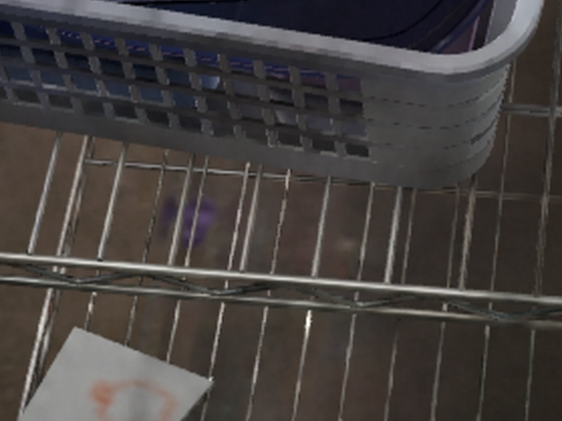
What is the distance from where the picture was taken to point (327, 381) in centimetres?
152.4

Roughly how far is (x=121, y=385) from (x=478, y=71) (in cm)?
60.6

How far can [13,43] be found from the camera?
2.522 ft

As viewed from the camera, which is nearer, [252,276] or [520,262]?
[252,276]

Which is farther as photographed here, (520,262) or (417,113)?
(520,262)

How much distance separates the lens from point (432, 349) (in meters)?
1.534

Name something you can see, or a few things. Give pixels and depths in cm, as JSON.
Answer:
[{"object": "flat white square", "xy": [113, 405], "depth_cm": 124.4}, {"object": "white basket", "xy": [405, 111], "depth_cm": 74.0}]

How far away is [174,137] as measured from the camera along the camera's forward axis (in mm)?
807

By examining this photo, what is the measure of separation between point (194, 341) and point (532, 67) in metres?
0.398

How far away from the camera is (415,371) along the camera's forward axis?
152.4 centimetres

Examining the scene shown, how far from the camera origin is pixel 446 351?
1.532 m

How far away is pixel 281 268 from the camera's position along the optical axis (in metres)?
1.585

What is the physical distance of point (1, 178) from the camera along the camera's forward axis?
65.17 inches

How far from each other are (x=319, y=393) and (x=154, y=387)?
0.967 feet

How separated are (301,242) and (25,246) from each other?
0.235m

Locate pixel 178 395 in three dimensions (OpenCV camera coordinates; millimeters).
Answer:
(-67, 121, 1244)

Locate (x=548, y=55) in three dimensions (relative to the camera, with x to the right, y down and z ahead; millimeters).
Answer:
(239, -138, 1688)

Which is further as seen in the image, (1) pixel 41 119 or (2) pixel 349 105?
(1) pixel 41 119
